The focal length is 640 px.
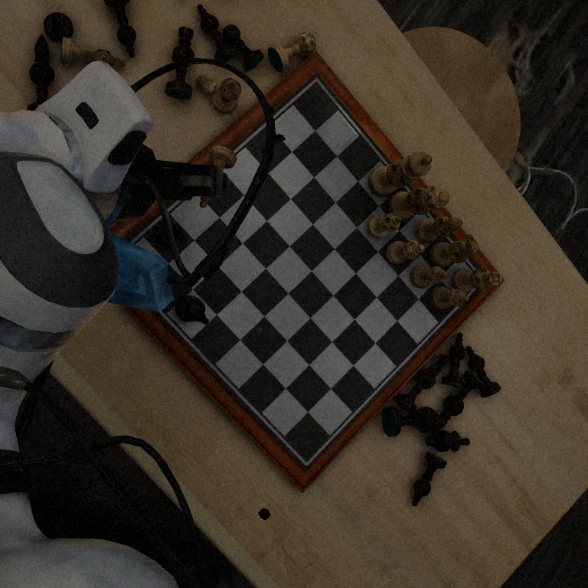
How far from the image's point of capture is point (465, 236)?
0.82 metres

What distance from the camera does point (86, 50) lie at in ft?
2.35

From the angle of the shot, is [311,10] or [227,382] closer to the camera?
[227,382]

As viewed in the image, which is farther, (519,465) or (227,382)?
(519,465)

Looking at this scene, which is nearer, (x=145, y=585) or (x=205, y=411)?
(x=145, y=585)

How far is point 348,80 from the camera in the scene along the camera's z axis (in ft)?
2.62

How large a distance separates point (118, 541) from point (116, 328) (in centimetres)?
112.5

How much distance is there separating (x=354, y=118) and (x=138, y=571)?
2.029ft

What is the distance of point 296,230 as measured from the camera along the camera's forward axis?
2.487ft

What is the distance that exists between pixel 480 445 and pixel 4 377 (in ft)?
2.24

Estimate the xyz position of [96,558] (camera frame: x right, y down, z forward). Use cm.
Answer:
(-8.6, 11.5, 27.7)

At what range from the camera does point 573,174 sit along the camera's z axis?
200.3 centimetres

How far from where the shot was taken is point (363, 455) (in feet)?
2.62

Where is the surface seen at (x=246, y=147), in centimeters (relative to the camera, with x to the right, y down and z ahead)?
(-5.5, -17.1, 74.4)

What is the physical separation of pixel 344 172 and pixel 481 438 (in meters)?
0.39

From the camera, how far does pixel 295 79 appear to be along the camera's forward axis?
0.76 metres

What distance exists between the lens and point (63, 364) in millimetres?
709
